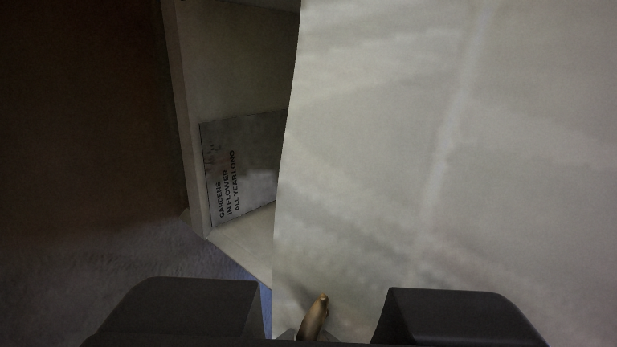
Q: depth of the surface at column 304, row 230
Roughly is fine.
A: Roughly 14cm.
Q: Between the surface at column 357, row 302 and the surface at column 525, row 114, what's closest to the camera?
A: The surface at column 525, row 114.
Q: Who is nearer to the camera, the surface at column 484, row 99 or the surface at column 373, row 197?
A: The surface at column 484, row 99.
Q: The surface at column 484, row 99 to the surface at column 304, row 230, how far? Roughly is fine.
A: Roughly 9cm.
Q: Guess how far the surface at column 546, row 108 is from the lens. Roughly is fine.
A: Roughly 8cm.
